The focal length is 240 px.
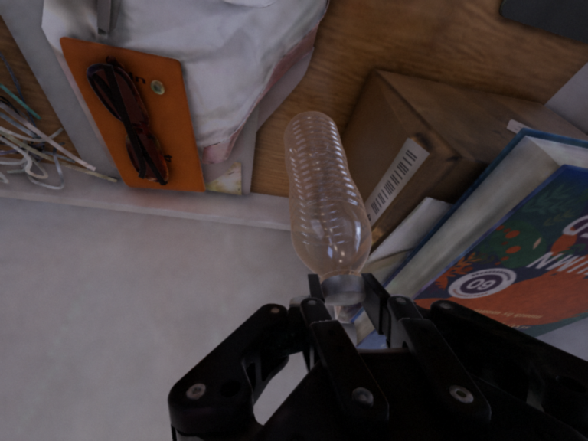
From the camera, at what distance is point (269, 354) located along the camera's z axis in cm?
11.1

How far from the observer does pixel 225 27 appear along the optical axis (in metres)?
0.187

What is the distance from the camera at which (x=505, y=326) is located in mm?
96

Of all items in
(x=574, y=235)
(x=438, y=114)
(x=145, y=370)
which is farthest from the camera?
(x=145, y=370)

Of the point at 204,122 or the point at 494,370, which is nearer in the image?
the point at 494,370

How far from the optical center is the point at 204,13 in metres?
0.184

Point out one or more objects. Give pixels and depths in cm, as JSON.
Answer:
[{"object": "clear plastic water bottle", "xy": [331, 252], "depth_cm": 15.4}, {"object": "glasses", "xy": [112, 94], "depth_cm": 21.2}]

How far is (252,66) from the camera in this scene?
8.12 inches

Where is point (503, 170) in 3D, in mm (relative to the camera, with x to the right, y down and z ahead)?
(108, -26, 124)

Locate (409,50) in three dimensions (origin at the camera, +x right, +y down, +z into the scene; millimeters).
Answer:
(115, -168, 238)

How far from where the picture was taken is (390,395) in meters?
0.069

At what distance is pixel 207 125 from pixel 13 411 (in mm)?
300

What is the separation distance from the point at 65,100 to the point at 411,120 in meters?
0.341

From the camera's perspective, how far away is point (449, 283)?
0.519 feet

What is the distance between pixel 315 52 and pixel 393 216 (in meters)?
0.182

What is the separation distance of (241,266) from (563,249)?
0.290m

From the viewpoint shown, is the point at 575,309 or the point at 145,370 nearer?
the point at 575,309

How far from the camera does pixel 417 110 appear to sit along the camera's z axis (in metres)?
0.170
